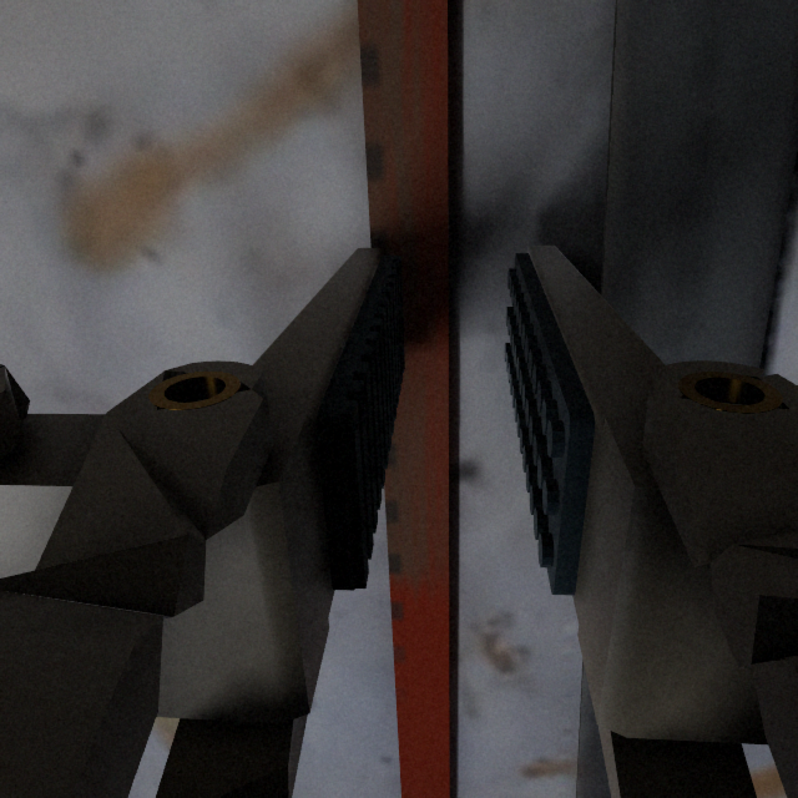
### how far ahead along the gripper direction is the spot at (x=752, y=26)
(Unit: centimetres)
0.6 centimeters

### How far left or right of the fingertips is the spot at (x=752, y=26), in centimetres?
Right by 3.9 centimeters

### From the wrist camera view, how far is the spot at (x=686, y=65) from the fingertips, in centimetres?
4.7 centimeters

### To point my fingers straight at the spot at (x=752, y=26), up or down in my image?
Up

